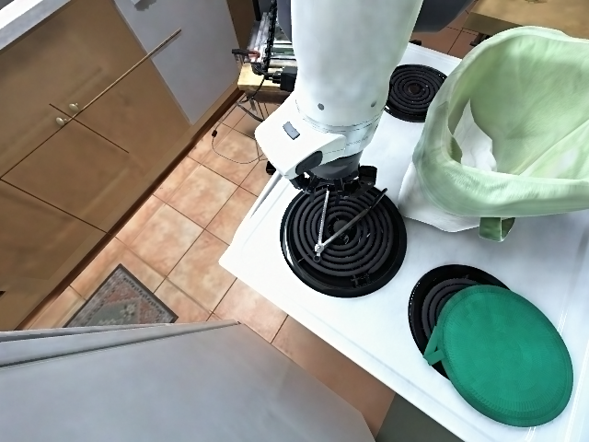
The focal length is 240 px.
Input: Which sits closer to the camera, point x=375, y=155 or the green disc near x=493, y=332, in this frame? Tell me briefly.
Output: Should be the green disc near x=493, y=332.
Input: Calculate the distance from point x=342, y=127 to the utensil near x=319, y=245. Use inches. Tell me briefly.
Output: Approximately 10.3 in.
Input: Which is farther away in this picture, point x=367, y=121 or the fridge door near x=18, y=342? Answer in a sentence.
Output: The fridge door near x=18, y=342 sits farther back.
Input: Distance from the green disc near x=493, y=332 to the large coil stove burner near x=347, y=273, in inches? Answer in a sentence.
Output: I'd say 9.4 in.
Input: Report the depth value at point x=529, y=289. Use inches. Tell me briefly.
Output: 16.1 in.
